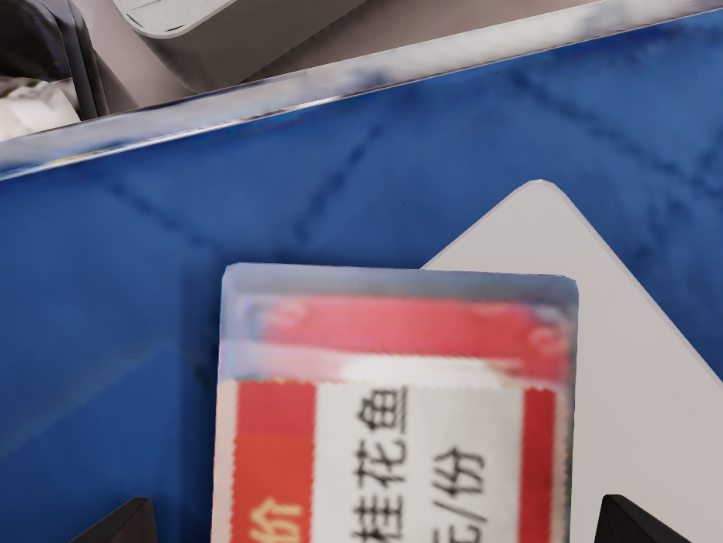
<question>Check: the spot at pixel 381,314 nearer than 6 centimetres to camera? Write 1 for yes and 0 for no.</question>
<answer>0</answer>
<question>What is the distance between the camera and the spot at pixel 294,440?</question>
<answer>10.7 centimetres.</answer>
<question>the depth at the spot at pixel 240,319?</question>
<answer>10.8 centimetres.</answer>
<question>What is the direct line distance between the spot at pixel 435,532 and the spot at pixel 381,314?</question>
<answer>3.7 centimetres.</answer>
